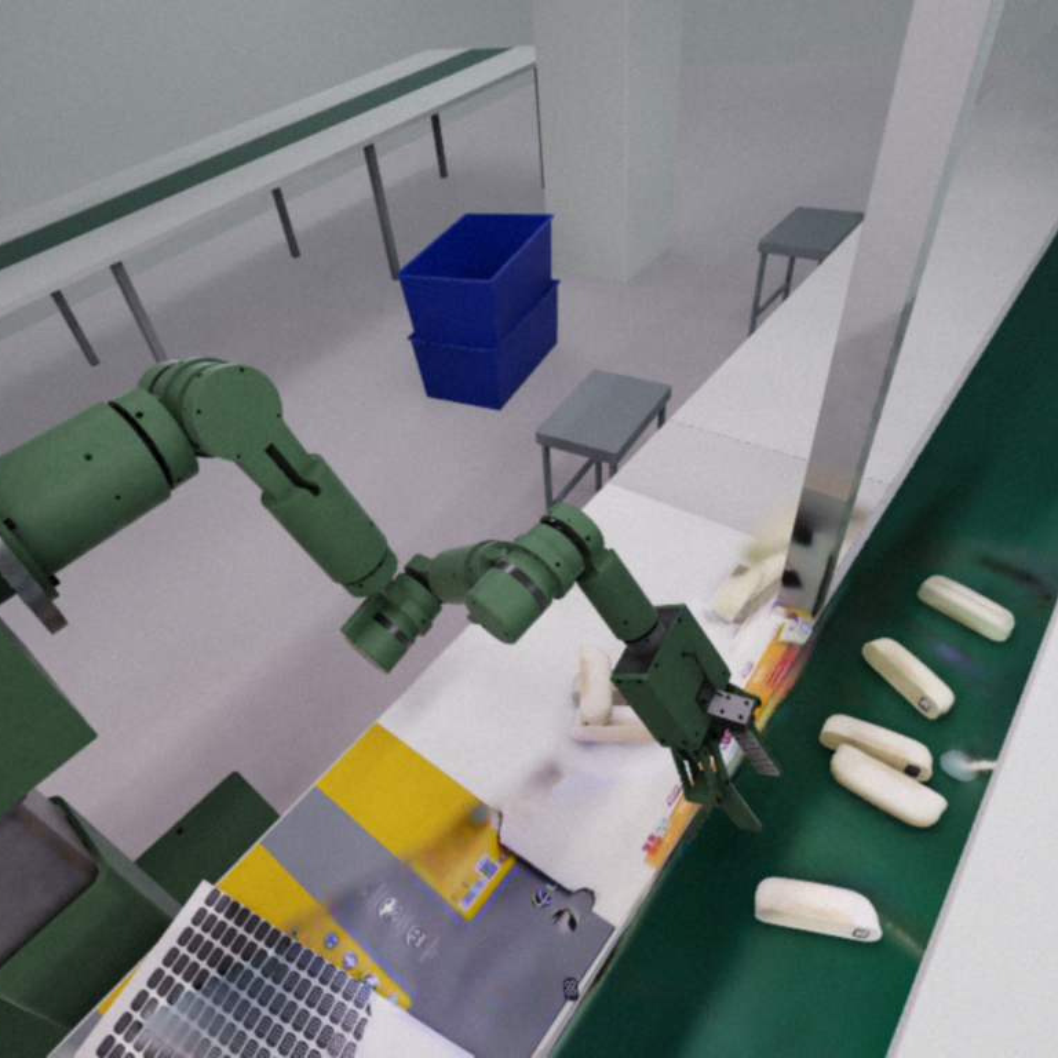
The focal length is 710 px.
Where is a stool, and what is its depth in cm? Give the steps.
Position in the image: (616, 398)
Edges: (544, 484), (645, 380)
Size in the image = √((645 - 544)² + (484 - 380)²) = 145 px
Real size ≈ 40.3 cm
Distance = focal length × real size / size in the image = 710 × 40.3 / 145 = 197.3 cm
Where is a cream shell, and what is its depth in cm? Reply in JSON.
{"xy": [728, 598], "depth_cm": 99.5}
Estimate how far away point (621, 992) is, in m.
0.698
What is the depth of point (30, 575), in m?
0.537
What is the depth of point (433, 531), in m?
2.352
